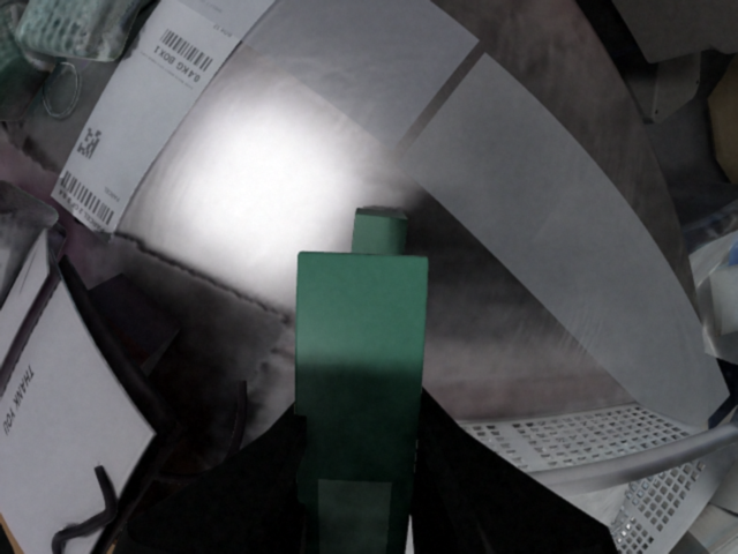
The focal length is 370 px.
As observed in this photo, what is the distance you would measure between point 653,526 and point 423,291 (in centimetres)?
39.7

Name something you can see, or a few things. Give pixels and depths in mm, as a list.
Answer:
- green box (370, 425): 86 mm
- dark box (126, 308): 218 mm
- white label strip (166, 96): 205 mm
- pale grey strip (650, 354): 263 mm

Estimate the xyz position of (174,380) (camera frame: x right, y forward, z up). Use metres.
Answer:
(-0.161, 0.270, -0.085)

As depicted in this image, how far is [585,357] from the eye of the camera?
0.871ft

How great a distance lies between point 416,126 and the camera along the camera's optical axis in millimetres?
217

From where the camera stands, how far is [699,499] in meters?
0.192

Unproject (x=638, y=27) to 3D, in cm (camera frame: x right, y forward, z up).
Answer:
(32.6, 29.1, 30.2)

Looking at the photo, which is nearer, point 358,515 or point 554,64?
point 358,515

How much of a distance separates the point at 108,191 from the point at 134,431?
0.607 ft

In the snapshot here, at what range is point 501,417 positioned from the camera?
0.920 ft

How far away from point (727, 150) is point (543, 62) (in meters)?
1.264

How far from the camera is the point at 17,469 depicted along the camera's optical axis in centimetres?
12.9

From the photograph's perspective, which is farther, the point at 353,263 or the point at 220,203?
the point at 220,203

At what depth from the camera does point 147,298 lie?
24.3cm

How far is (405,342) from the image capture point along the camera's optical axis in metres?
0.086

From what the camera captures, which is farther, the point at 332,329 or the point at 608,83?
the point at 608,83

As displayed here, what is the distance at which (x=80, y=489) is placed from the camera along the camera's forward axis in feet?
0.405

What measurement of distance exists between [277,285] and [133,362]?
0.366ft
